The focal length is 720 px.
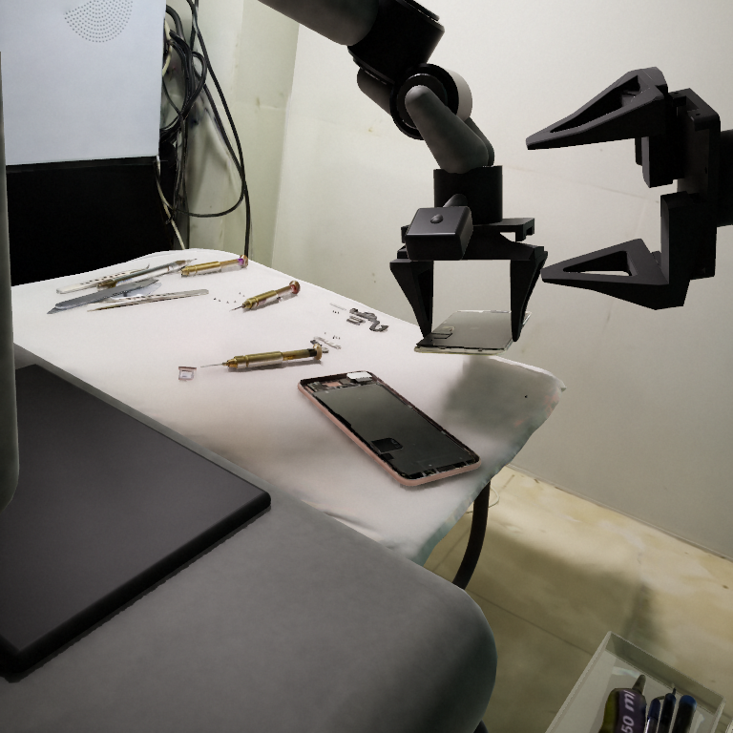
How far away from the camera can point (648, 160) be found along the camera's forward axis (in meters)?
0.456

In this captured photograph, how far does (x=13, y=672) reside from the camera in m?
0.267

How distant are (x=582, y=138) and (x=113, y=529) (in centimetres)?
33.0

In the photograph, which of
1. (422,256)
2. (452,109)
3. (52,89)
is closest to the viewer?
(422,256)

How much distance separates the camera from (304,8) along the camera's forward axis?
547mm

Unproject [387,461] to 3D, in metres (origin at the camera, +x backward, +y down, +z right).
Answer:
(-0.525, 0.069, 0.016)

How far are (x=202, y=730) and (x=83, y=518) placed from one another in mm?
124

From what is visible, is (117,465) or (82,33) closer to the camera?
(117,465)

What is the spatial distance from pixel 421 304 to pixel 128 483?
33.2 centimetres

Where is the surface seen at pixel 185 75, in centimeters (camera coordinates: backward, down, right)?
(-92.7, -37.3, -23.2)

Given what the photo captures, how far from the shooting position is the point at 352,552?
360 mm

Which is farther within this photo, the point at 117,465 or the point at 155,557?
the point at 117,465

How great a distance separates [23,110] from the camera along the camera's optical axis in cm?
76.4

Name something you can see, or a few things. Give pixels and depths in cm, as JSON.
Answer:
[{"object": "glue tube", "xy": [622, 701], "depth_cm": 65.8}, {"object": "brass screwdriver", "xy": [230, 363], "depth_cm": 62.8}, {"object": "opened phone housing", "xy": [455, 470], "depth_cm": 53.3}]

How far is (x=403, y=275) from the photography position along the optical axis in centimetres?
61.3

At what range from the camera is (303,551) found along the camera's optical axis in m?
0.354

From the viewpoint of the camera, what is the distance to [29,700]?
0.258 metres

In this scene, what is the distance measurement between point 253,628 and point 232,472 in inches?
4.14
